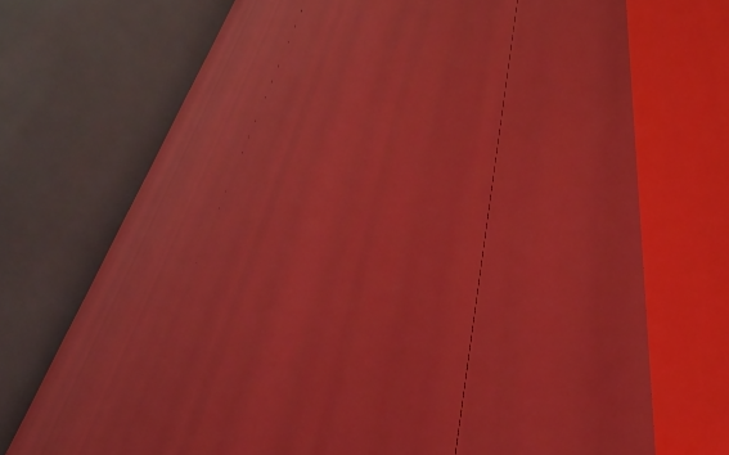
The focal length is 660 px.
[INFO] nearer of the point at (138, 221) and the point at (167, 429): point at (167, 429)
[INFO] nearer the camera, the point at (313, 172) or the point at (658, 208): point at (658, 208)
[INFO] which farther the point at (327, 221) vs the point at (233, 160): point at (233, 160)
[INFO] measured depth of the point at (282, 22) (millimeters): 110
